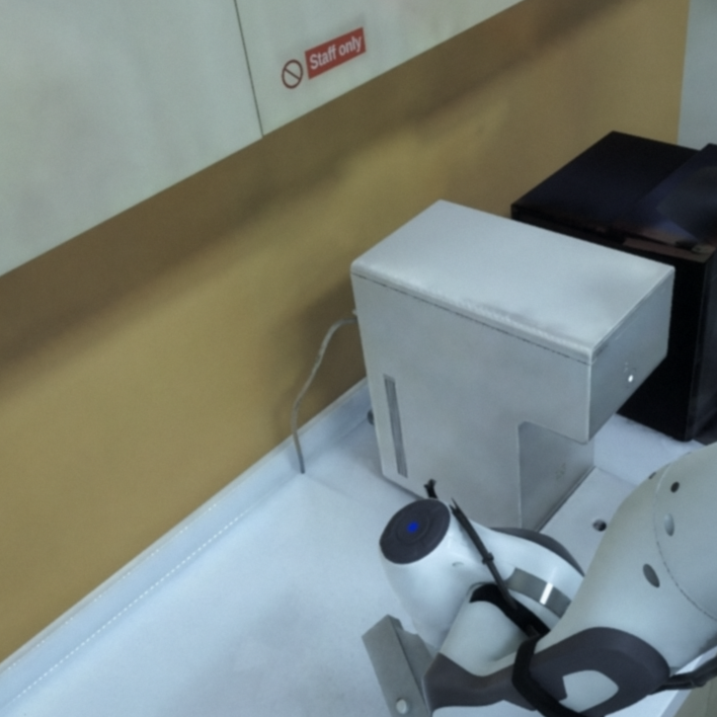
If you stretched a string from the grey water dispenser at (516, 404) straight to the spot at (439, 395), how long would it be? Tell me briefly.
12.0 cm
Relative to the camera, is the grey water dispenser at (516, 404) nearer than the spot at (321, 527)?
yes
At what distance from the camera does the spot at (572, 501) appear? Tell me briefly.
Depth: 123.5 cm.
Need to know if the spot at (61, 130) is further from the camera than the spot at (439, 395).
no
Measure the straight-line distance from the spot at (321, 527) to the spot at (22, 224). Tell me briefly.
Best guess: 78.7 cm.
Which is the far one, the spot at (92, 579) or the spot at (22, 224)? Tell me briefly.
The farther one is the spot at (92, 579).
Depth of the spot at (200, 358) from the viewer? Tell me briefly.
Close to 117.9 cm.
